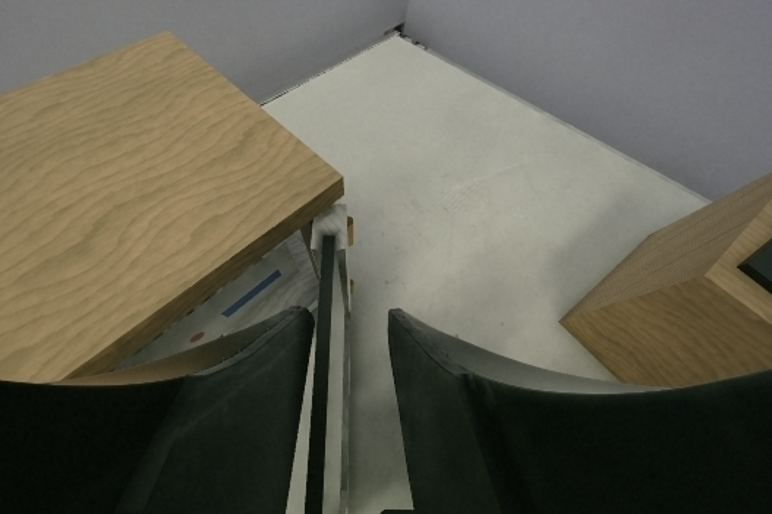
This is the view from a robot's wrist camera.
Would the hand remain short of the spot at pixel (728, 259) following a 2 inches forward move along its axis? Return a boolean. False
Would the hand remain short of the spot at pixel (198, 341) following a 4 inches forward move along its axis? Return a boolean. False
Would the hand remain short of the spot at pixel (103, 223) following a 0.8 inches forward move along its axis? Return a boolean. False
